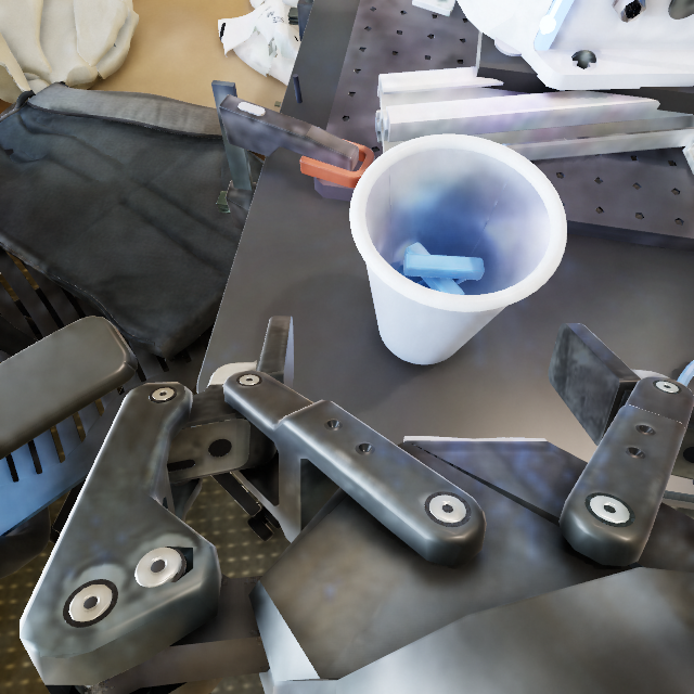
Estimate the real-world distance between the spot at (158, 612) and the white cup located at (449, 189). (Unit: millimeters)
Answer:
223 mm
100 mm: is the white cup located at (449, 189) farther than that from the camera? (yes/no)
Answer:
yes
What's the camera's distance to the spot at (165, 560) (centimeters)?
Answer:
7.1 cm
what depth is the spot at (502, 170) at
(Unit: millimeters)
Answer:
224 mm
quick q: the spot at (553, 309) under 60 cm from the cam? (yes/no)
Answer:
yes
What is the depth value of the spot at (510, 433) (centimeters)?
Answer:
27.5 cm
